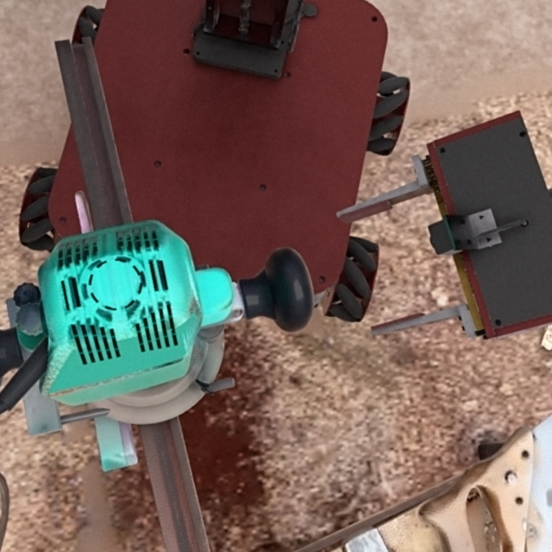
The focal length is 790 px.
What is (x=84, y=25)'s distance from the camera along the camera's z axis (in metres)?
1.618

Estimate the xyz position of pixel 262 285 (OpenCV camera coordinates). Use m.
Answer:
(-0.011, 0.008, 0.630)

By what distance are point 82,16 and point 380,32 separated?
0.629m

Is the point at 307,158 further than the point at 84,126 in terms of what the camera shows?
Yes

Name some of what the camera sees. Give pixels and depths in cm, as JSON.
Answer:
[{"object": "green plunge router", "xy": [102, 310], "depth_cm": 47.5}, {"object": "long brown beam", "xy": [167, 438], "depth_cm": 74.8}]

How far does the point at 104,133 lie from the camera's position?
0.793 m

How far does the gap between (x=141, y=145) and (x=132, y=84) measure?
0.123m

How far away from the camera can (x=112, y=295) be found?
0.478m

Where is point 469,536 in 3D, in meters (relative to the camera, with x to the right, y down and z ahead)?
(0.186, 0.251, 0.777)

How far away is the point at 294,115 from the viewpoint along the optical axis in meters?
1.462

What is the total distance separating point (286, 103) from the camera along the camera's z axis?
146.5 centimetres

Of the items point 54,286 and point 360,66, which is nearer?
point 54,286

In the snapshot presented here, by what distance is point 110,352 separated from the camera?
492 mm

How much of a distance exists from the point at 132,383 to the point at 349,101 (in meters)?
1.040

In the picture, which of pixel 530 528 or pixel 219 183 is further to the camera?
pixel 219 183

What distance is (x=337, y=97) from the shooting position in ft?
4.850

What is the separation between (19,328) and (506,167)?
37.6 centimetres

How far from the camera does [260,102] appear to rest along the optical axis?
1.461 m
